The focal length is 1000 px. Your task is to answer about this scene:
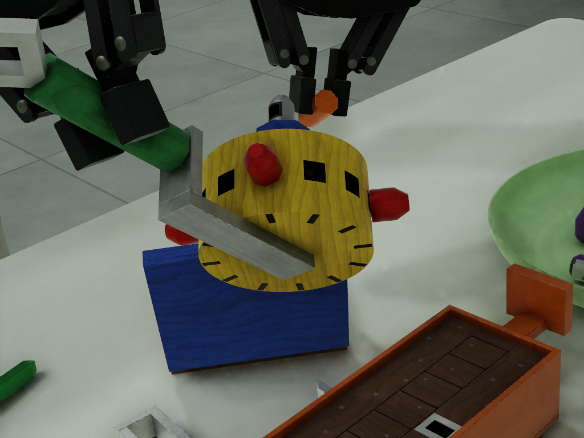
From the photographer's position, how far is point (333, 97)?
0.49 meters

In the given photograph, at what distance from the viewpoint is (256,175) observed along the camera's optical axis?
0.36 m

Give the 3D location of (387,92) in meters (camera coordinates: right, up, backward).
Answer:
(0.084, 0.111, -0.881)

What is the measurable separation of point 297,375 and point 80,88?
25.5 centimetres

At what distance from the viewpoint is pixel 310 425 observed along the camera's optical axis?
1.432ft

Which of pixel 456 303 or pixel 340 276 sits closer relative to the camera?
pixel 340 276

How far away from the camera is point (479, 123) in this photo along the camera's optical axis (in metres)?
0.80

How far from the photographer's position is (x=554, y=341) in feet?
1.76

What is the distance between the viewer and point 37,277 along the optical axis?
25.59 inches

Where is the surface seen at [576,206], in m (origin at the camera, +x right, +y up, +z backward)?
(0.186, 0.008, -0.656)

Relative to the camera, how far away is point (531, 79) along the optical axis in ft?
2.87

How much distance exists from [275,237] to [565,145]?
1.426ft

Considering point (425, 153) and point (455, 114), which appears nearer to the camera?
point (425, 153)

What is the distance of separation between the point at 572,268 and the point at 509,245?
0.05 metres

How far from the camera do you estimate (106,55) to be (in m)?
0.32

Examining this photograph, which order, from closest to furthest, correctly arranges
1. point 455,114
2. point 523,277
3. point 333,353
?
point 523,277, point 333,353, point 455,114

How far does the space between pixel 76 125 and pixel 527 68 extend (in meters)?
0.65
